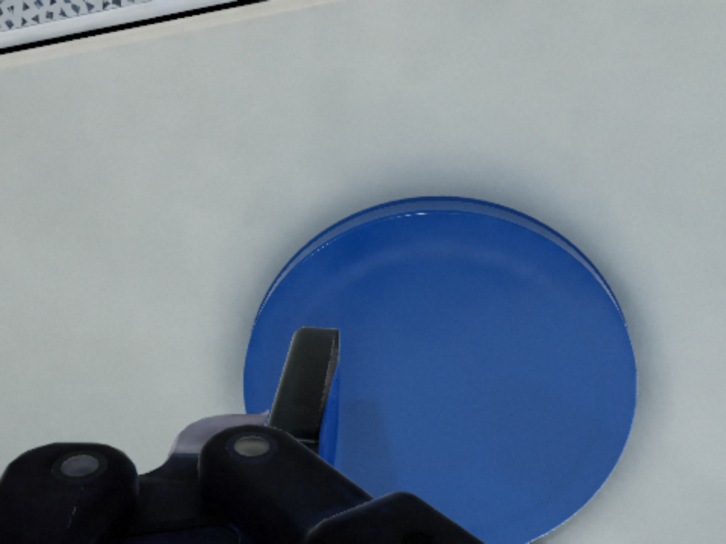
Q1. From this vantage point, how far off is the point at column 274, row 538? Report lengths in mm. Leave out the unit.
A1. 100

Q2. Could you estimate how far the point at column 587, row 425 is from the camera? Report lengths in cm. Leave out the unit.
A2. 19.2

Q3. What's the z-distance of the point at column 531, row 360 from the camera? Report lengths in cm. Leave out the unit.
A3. 18.8

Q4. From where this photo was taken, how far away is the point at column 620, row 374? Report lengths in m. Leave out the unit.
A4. 0.187

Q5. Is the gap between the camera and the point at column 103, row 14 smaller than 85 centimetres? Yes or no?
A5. yes

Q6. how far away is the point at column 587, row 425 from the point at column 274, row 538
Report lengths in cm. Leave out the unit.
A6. 10.6

